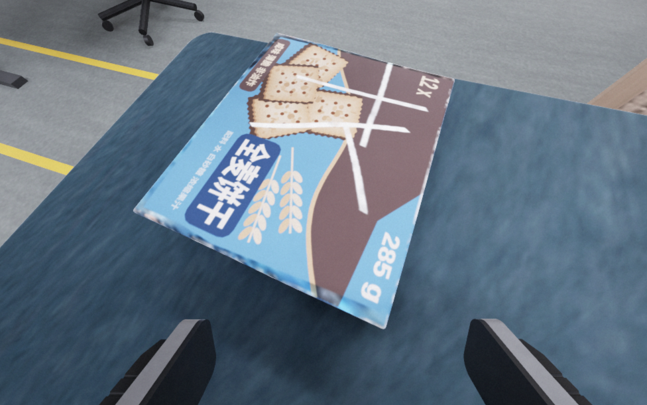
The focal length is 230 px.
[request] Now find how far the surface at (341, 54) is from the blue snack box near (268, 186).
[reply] 4.8 inches
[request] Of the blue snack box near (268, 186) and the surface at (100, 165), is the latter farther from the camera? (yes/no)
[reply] yes
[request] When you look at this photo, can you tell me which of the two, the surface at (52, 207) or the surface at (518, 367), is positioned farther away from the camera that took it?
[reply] the surface at (52, 207)
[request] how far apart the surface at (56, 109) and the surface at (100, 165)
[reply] 66.5 inches
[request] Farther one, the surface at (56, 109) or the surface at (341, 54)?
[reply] the surface at (56, 109)
